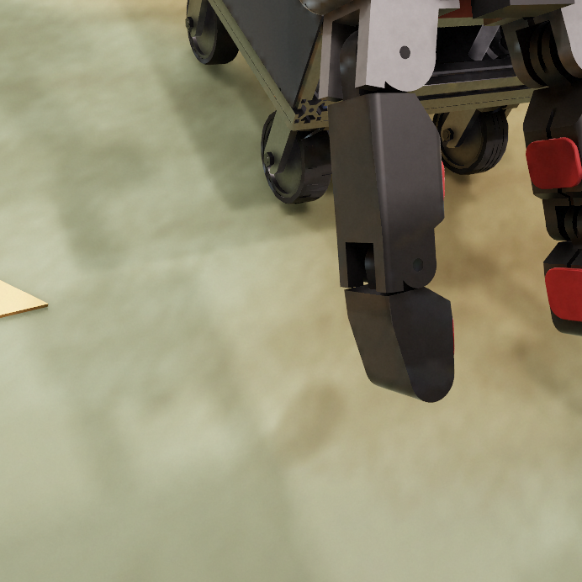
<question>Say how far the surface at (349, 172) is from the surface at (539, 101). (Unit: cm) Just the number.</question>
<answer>13.8</answer>
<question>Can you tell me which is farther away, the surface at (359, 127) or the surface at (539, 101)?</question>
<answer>surface at (539, 101)</answer>
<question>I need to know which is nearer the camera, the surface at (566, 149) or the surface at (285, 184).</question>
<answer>surface at (566, 149)</answer>
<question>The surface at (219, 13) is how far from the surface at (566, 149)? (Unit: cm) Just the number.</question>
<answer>70.9</answer>
